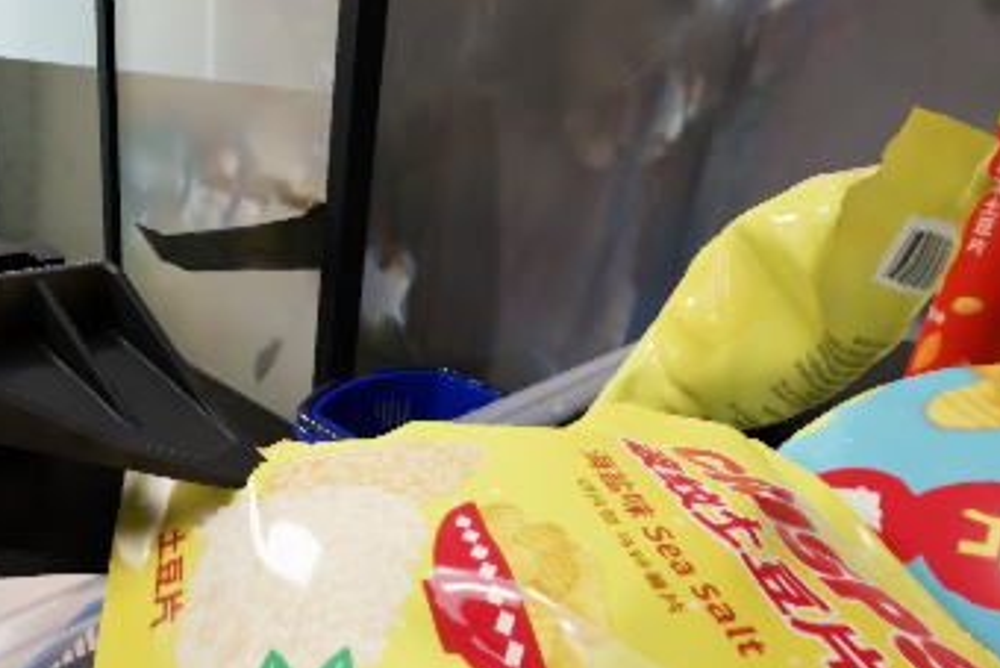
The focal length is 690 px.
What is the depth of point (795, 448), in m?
0.264
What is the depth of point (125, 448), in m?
0.168
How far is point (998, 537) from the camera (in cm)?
20.2
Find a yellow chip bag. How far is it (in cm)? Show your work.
Position in the image: (783, 334)
Opposite edges: (742, 214), (866, 370)
Span in the image = √((866 − 742)² + (370 − 214)²) = 199 px
Physical span ≈ 8.6 cm
Depth = focal length × physical span ÷ span in the image = 690 × 8.6 ÷ 199 = 29.8 cm
